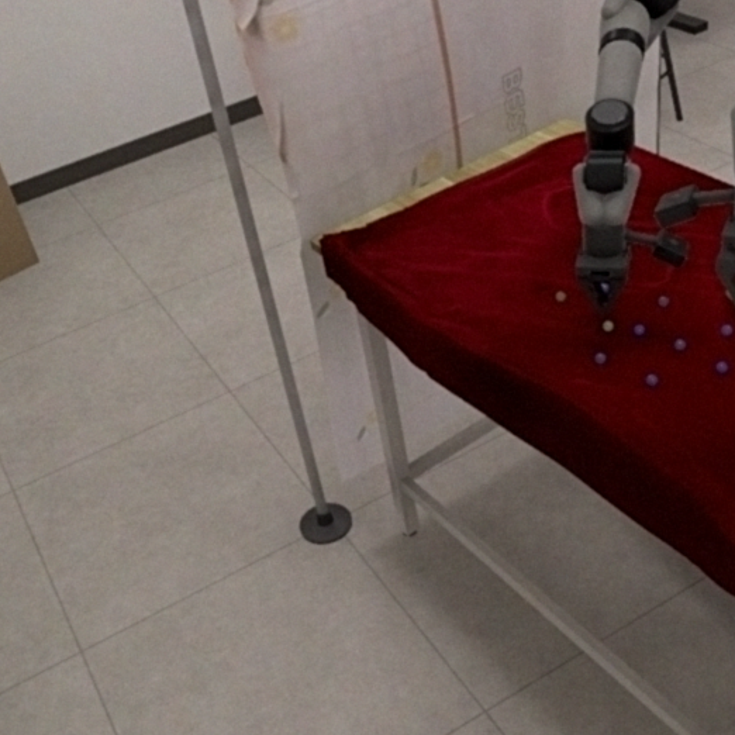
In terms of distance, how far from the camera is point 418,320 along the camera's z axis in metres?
1.587

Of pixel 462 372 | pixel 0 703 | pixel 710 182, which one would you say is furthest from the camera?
pixel 0 703

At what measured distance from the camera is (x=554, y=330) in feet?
4.997

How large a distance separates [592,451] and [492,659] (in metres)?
0.768

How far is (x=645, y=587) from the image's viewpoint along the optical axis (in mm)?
2044

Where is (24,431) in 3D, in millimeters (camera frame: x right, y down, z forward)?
(-915, 172, 2768)

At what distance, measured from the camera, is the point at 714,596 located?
2002 mm

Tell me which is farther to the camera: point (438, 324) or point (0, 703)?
point (0, 703)

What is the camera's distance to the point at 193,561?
2.293 meters

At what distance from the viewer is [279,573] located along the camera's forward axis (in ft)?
7.297

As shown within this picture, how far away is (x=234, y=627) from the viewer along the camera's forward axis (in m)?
2.127

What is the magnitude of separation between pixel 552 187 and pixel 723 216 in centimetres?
30.4

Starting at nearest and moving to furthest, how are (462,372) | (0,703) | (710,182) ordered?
(462,372)
(710,182)
(0,703)

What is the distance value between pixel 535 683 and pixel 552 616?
17.4cm

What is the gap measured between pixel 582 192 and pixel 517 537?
1.011m

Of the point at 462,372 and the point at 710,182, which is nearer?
the point at 462,372

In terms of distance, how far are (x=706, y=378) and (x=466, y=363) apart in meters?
0.335

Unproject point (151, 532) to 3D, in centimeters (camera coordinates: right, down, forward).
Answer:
(-49.8, 38.2, 238.5)

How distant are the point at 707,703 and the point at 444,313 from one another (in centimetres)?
86.2

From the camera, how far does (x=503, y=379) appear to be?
145.0cm

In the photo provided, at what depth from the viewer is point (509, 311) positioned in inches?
62.05

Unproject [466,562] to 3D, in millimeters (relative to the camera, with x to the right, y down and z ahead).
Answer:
(208, 409, 2167)
